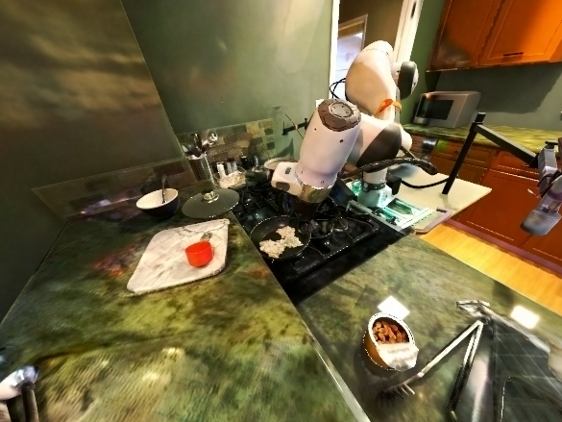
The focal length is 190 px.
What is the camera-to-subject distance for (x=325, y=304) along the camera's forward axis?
502 millimetres

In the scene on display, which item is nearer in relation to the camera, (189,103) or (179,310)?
(179,310)

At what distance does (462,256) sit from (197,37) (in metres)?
2.548

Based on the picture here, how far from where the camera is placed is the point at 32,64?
498 mm

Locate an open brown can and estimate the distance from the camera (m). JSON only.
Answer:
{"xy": [383, 338], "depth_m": 0.376}

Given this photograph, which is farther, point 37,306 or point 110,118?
point 110,118

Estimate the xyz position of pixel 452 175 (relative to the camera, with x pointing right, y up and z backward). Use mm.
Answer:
(1004, 209, -1047)

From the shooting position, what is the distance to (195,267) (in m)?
0.421

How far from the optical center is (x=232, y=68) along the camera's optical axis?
1113 mm

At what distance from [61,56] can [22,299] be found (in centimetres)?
59.3

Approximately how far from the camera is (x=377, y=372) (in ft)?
1.223

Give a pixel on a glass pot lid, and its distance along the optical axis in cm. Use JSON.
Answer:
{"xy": [218, 207], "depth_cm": 60.6}

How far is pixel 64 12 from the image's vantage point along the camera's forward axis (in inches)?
19.09

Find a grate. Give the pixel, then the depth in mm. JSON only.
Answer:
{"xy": [320, 259], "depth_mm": 583}

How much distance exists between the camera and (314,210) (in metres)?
0.438

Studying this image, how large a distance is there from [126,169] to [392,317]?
914mm

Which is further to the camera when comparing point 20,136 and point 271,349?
point 20,136

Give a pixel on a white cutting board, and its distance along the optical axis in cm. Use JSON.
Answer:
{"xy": [162, 270], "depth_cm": 42.6}

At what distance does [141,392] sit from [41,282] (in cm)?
40.9

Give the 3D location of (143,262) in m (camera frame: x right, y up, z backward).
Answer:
(-0.321, -0.122, -0.452)

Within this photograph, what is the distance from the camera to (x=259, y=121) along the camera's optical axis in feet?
4.318
